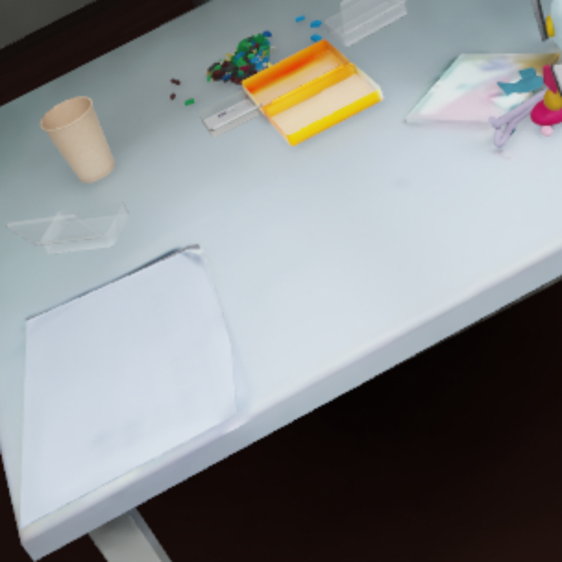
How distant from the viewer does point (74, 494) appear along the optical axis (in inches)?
39.23

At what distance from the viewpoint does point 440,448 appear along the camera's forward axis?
188.9 centimetres

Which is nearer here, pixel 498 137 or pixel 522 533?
pixel 498 137

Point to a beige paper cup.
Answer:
(85, 154)

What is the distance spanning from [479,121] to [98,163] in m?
0.497

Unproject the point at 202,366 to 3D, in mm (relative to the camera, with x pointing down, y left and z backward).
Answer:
(83, 76, -1071)

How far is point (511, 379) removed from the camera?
1.952 meters

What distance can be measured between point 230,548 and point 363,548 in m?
0.238

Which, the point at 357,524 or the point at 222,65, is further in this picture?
the point at 357,524

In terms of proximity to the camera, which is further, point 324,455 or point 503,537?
point 324,455

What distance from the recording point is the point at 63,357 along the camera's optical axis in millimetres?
1162

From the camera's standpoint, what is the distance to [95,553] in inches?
77.83

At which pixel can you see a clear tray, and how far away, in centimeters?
(376,12), 144.5 centimeters

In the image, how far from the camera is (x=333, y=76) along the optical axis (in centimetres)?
139.9

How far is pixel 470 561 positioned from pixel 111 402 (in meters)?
0.827

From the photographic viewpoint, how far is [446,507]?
179.1 centimetres

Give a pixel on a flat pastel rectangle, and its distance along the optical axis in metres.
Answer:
(479,73), 1.297 metres

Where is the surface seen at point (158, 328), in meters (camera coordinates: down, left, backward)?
(0.049, 0.127, -1.144)

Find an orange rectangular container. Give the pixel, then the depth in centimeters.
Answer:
[296,87], 143.5 centimeters

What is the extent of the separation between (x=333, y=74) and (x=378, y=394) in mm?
799

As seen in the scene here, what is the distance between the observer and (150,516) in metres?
1.999
